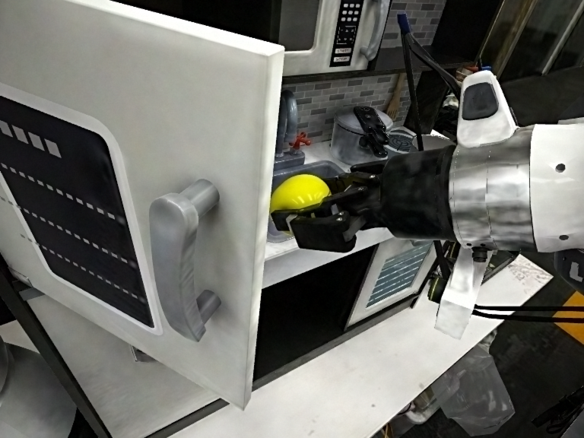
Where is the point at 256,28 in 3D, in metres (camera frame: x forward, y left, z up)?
(0.352, 0.036, 0.194)

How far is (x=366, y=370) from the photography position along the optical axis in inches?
37.84

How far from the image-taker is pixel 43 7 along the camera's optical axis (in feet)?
0.446

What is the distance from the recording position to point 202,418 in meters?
0.823

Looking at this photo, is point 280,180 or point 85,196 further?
point 280,180

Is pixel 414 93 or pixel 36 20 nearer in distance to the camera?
pixel 36 20

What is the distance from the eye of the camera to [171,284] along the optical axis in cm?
15.0

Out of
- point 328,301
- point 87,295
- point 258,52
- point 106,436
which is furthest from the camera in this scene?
point 328,301

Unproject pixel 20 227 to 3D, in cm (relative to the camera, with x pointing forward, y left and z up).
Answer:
(27.5, 21.6, -0.7)

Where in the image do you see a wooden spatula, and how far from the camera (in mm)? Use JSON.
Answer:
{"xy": [392, 106], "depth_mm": 881}

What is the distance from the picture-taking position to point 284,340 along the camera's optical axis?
91.4cm

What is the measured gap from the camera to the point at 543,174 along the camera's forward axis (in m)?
0.204

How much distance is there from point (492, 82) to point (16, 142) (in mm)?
314

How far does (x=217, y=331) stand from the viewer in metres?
0.225

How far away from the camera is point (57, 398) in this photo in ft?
1.898

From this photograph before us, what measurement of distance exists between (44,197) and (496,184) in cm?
29.2

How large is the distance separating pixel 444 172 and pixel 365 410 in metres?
0.818

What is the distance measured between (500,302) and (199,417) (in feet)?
3.410
